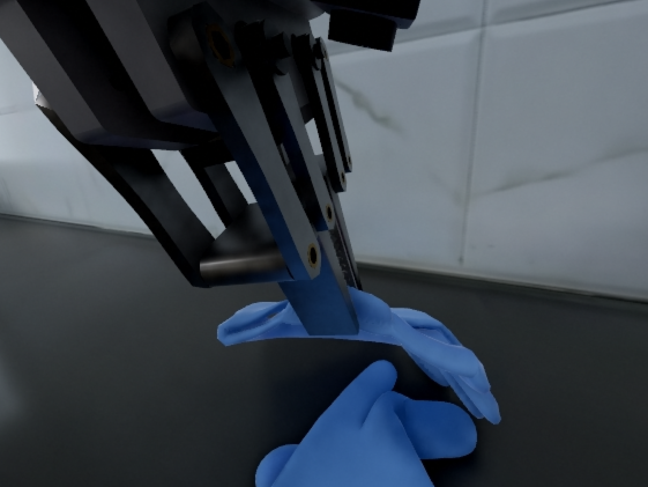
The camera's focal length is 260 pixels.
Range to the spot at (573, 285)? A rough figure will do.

12in.

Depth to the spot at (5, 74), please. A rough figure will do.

26in.

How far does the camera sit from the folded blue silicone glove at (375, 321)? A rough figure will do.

5in.

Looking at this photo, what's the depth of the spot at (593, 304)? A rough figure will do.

11in.

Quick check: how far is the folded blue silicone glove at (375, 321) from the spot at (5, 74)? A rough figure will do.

43in.

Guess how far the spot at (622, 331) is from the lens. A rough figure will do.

10in.

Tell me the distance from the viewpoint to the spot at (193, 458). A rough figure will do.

8in.

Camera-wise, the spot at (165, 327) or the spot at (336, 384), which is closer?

The spot at (336, 384).

